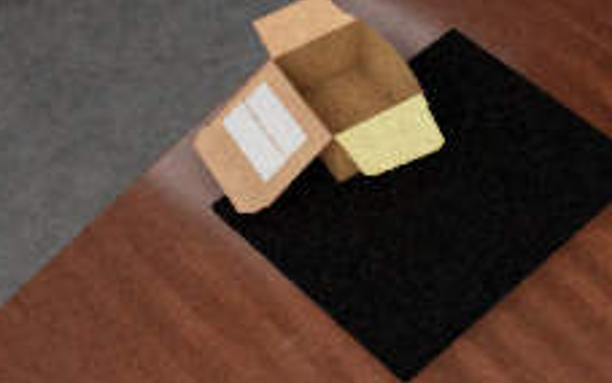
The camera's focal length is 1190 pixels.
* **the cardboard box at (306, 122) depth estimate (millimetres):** 1003
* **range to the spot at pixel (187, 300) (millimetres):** 981
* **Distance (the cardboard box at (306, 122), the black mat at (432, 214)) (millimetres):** 131
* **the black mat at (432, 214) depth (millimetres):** 999
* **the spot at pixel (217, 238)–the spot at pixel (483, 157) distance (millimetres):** 239
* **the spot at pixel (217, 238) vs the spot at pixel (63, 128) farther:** spot at pixel (63, 128)
